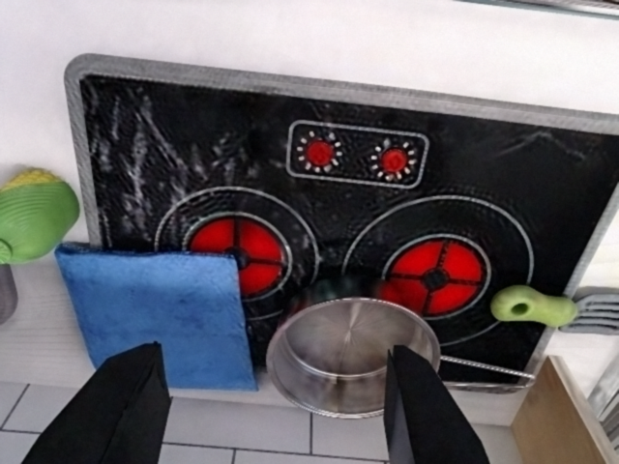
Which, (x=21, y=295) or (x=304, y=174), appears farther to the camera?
(x=21, y=295)

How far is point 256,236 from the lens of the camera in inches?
10.44

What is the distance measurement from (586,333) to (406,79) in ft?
0.66

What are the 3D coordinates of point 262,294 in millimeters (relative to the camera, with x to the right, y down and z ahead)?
(-27, 37, 287)

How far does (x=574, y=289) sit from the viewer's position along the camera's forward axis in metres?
0.28

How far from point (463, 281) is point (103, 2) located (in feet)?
0.75

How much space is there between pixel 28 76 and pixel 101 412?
7.46 inches

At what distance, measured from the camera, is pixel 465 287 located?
11.09 inches

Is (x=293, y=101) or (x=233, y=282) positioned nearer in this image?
(x=293, y=101)

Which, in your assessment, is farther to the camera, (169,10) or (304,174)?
(304,174)

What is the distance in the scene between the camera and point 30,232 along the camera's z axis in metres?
0.22

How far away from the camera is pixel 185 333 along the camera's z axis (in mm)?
297

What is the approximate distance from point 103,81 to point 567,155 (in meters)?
0.22

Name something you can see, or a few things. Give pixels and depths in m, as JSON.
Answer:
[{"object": "blue cloth", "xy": [182, 289], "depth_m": 0.278}, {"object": "silver metal pot", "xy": [329, 374], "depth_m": 0.320}, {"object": "spatula", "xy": [549, 314], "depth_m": 0.274}]

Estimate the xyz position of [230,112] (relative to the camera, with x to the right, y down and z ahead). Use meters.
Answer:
(-0.037, -0.056, 0.229)

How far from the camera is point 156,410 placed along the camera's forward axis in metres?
0.11

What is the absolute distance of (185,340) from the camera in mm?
300

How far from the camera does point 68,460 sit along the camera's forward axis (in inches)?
3.38
